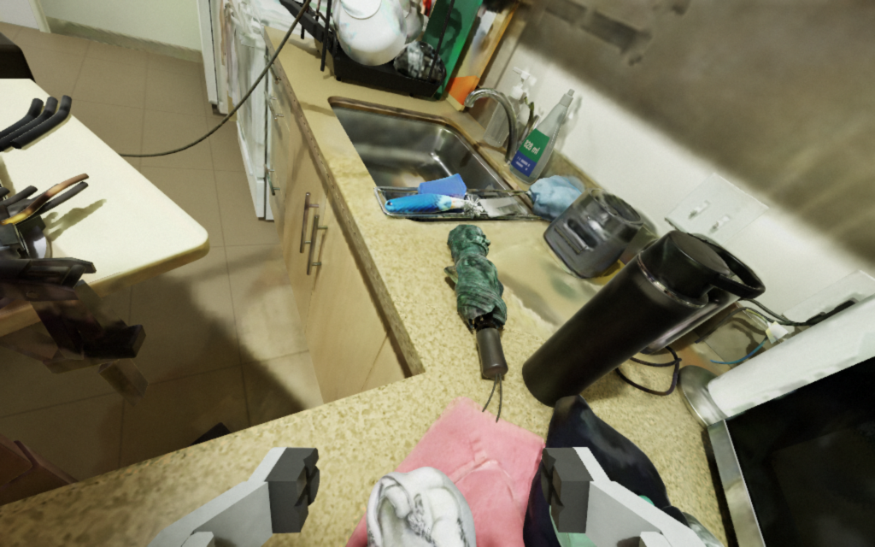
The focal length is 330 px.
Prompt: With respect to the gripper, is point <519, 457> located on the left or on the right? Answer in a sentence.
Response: From the hand's current position, point <519, 457> is to the right.

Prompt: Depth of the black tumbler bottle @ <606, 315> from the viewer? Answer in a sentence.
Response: In camera coordinates, the black tumbler bottle @ <606, 315> has a depth of 34.1 cm.

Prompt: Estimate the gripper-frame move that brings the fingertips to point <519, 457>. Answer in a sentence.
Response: Go 9.4 cm to the right, 17.7 cm down and 22.6 cm forward.

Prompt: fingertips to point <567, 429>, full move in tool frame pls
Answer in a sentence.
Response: You'd move 15.5 cm to the right, 15.7 cm down and 24.7 cm forward.

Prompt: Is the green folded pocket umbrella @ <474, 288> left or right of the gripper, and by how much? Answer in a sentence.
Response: The arm's lateral step to align the jaws with the green folded pocket umbrella is 5.6 cm to the right.

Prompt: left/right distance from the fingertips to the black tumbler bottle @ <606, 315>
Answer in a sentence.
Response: Measured left/right from the fingertips, the black tumbler bottle @ <606, 315> sits 17.8 cm to the right.

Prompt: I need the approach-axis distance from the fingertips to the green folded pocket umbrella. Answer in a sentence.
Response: Depth-wise, along the approach, the green folded pocket umbrella lies in front of the fingers by 36.0 cm.

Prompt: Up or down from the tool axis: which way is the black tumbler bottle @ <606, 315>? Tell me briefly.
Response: The gripper should go down.

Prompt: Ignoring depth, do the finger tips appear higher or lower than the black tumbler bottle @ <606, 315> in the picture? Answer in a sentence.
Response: The finger tips are lower in the picture.

